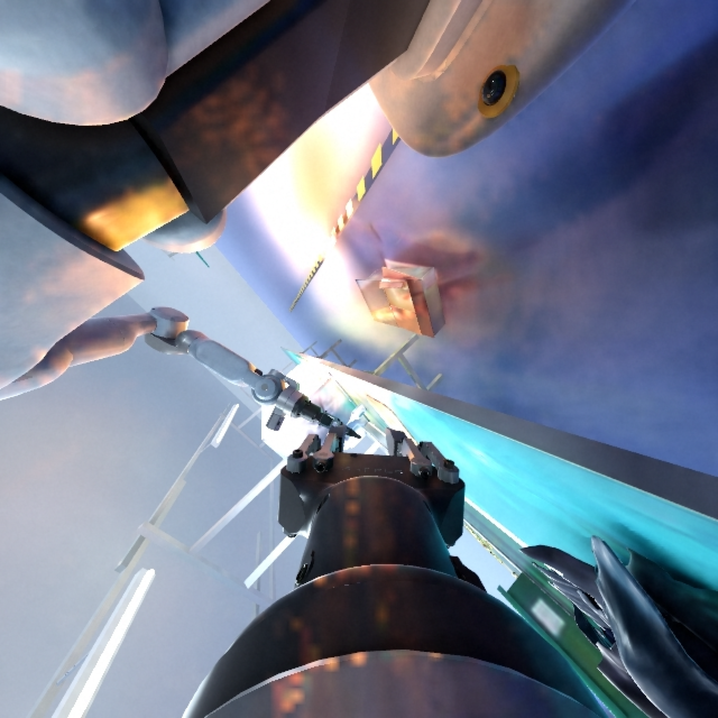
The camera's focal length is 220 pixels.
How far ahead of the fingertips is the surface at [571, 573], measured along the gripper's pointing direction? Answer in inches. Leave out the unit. 0.2
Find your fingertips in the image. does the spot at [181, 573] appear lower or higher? lower
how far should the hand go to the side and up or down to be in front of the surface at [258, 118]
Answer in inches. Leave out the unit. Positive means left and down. (4.8, -13.6)
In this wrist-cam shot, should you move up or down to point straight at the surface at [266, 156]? up
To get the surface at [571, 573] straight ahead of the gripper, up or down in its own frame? down
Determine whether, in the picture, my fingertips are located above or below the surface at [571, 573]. above
